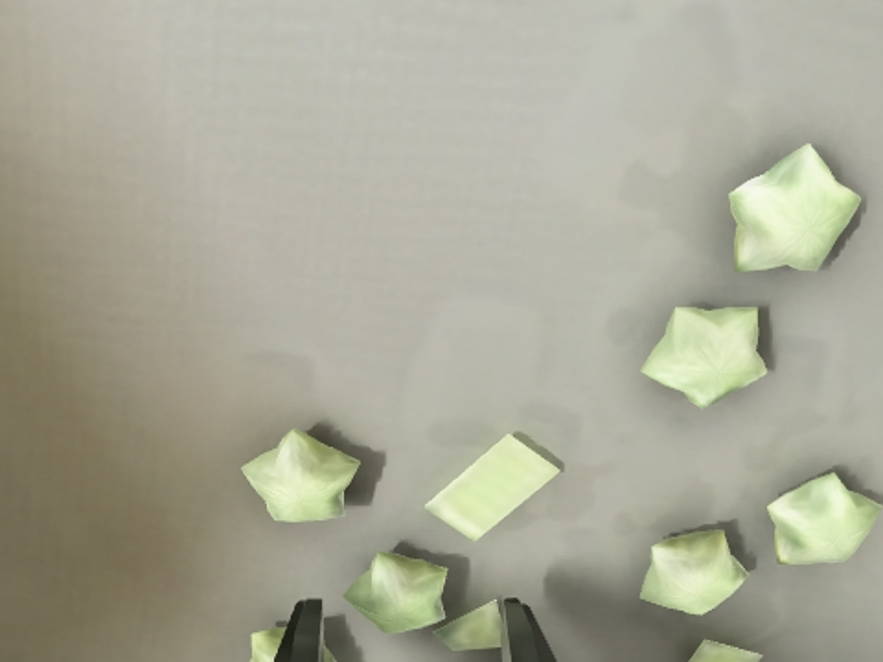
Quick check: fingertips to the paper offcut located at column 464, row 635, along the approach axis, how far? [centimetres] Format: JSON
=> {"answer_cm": 0.6}
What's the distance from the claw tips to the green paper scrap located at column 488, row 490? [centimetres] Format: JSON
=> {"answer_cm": 2.0}
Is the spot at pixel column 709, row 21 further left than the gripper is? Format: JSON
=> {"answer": false}
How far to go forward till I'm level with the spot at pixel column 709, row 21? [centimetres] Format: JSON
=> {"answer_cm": 1.7}
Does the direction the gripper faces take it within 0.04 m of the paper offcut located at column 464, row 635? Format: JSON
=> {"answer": true}
